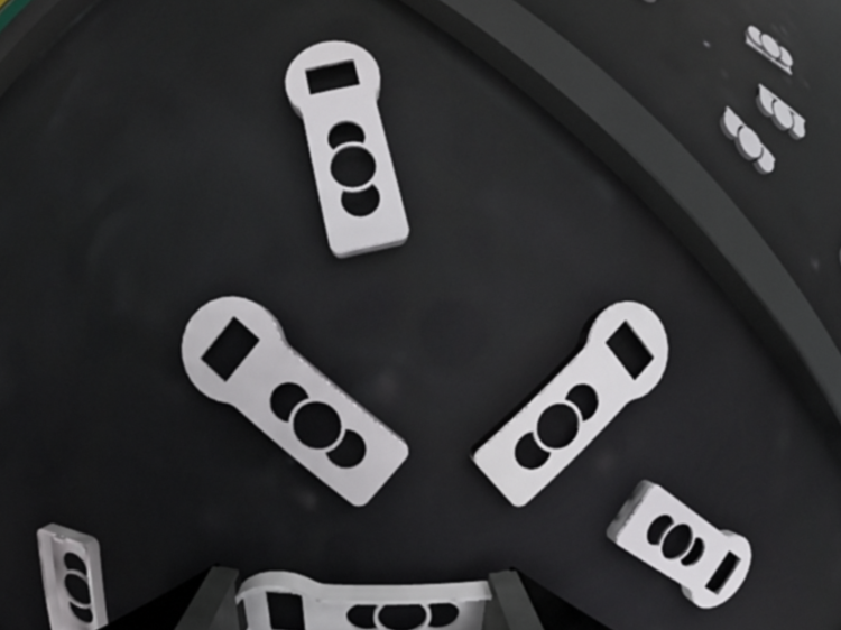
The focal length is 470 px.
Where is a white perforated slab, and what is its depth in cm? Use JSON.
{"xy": [354, 230], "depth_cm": 10.7}
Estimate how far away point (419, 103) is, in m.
0.118
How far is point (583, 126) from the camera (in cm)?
11.2
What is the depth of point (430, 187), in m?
0.115
